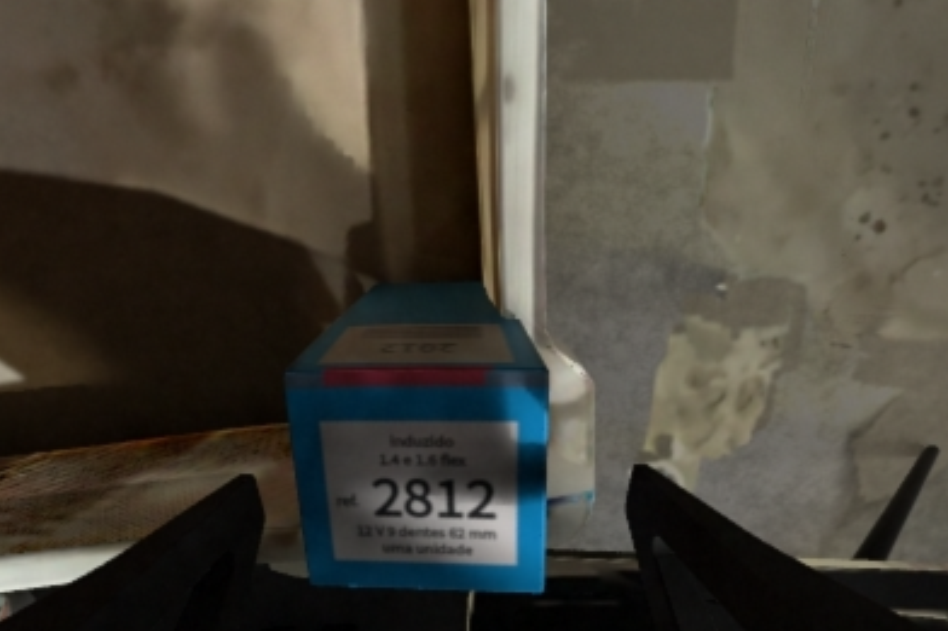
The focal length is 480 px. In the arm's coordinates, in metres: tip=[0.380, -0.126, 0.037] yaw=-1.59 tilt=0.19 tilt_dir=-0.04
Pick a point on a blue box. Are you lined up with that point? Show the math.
Blue box: at (390, 441)
Going straight down, the gripper lands at: (447, 463)
Gap right in the image ≈ -0.014 m
Gap up in the image ≈ 0.005 m
Image right, in the arm's axes = (cos(yaw), sin(yaw)) = (cos(-1.59), sin(-1.59)) = (-0.019, -1.000)
Image up, in the arm's axes = (-sin(yaw), cos(yaw)) = (1.000, -0.019)
Move = gap right × image right + gap up × image up = -0.014 × (-0.019, -1.000) + 0.005 × (1.000, -0.019) = (0.005, 0.014) m
Goal = tip + move = (0.380, -0.126) + (0.005, 0.014) = (0.385, -0.112) m
Length of the move = √(0.005² + 0.014²) = 0.015 m
Lined up (within 0.02 m)? 0.015 < 0.02, so yes
